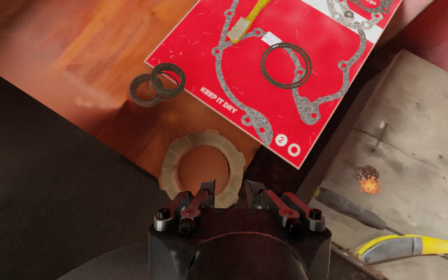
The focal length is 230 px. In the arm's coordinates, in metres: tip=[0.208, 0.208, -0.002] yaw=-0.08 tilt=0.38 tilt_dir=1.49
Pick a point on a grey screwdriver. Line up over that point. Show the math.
Grey screwdriver: pixel (339, 206)
Going straight down, the gripper lands at: (229, 183)
Offset right in the picture ≈ 0.153 m
Offset up in the picture ≈ -0.025 m
Picture right, in the arm's axes = (cos(yaw), sin(yaw)) = (cos(-0.08), sin(-0.08)) = (0.997, -0.080)
Picture up, in the arm's axes = (-sin(yaw), cos(yaw)) = (0.080, 0.997)
Move = offset right × picture right + offset up × picture up = 0.153 × (0.997, -0.080) + (-0.025) × (0.080, 0.997) = (0.151, -0.037) m
New position = tip + move = (0.208, 0.208) + (0.151, -0.037) = (0.359, 0.171) m
Distance to move = √(0.151² + (-0.037)²) = 0.155 m
Lined up before the move (within 0.02 m)? 0.155 ≥ 0.02, so no
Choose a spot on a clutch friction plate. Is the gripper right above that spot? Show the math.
Clutch friction plate: pixel (234, 161)
Going straight down, the gripper lands at: (229, 183)
Offset right in the picture ≈ 0.006 m
Offset up in the picture ≈ 0.026 m
Picture right, in the arm's axes = (cos(yaw), sin(yaw)) = (cos(-0.08), sin(-0.08)) = (0.997, -0.080)
Picture up, in the arm's axes = (-sin(yaw), cos(yaw)) = (0.080, 0.997)
Move = offset right × picture right + offset up × picture up = 0.006 × (0.997, -0.080) + 0.026 × (0.080, 0.997) = (0.008, 0.025) m
New position = tip + move = (0.208, 0.208) + (0.008, 0.025) = (0.216, 0.233) m
Distance to move = √(0.008² + 0.025²) = 0.026 m
Lined up (within 0.02 m)? 0.026 ≥ 0.02, so no
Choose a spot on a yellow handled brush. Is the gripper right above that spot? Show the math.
Yellow handled brush: pixel (243, 23)
Going straight down, the gripper lands at: (229, 183)
Offset right in the picture ≈ 0.019 m
Offset up in the picture ≈ 0.200 m
Picture right, in the arm's axes = (cos(yaw), sin(yaw)) = (cos(-0.08), sin(-0.08)) = (0.997, -0.080)
Picture up, in the arm's axes = (-sin(yaw), cos(yaw)) = (0.080, 0.997)
Move = offset right × picture right + offset up × picture up = 0.019 × (0.997, -0.080) + 0.200 × (0.080, 0.997) = (0.035, 0.198) m
New position = tip + move = (0.208, 0.208) + (0.035, 0.198) = (0.243, 0.406) m
Distance to move = √(0.035² + 0.198²) = 0.201 m
Lined up (within 0.02 m)? 0.201 ≥ 0.02, so no
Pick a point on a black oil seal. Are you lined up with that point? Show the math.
Black oil seal: pixel (176, 68)
Going straight down, the gripper lands at: (229, 183)
Offset right in the picture ≈ -0.064 m
Offset up in the picture ≈ 0.135 m
Picture right, in the arm's axes = (cos(yaw), sin(yaw)) = (cos(-0.08), sin(-0.08)) = (0.997, -0.080)
Picture up, in the arm's axes = (-sin(yaw), cos(yaw)) = (0.080, 0.997)
Move = offset right × picture right + offset up × picture up = -0.064 × (0.997, -0.080) + 0.135 × (0.080, 0.997) = (-0.053, 0.140) m
New position = tip + move = (0.208, 0.208) + (-0.053, 0.140) = (0.155, 0.348) m
Distance to move = √((-0.053)² + 0.140²) = 0.150 m
Lined up (within 0.02 m)? 0.150 ≥ 0.02, so no
